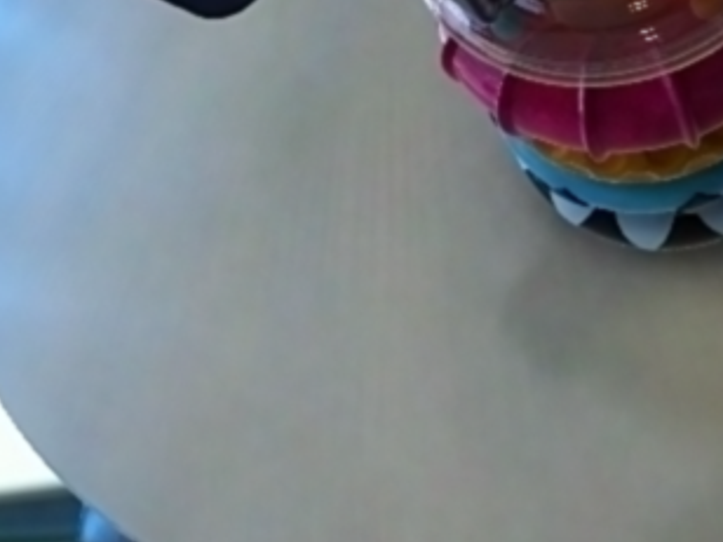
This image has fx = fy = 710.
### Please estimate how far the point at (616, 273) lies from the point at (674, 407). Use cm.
5 cm

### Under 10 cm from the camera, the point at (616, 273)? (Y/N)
N

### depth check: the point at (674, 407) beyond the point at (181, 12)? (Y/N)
N

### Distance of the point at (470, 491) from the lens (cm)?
23 cm

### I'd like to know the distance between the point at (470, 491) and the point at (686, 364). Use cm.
8 cm

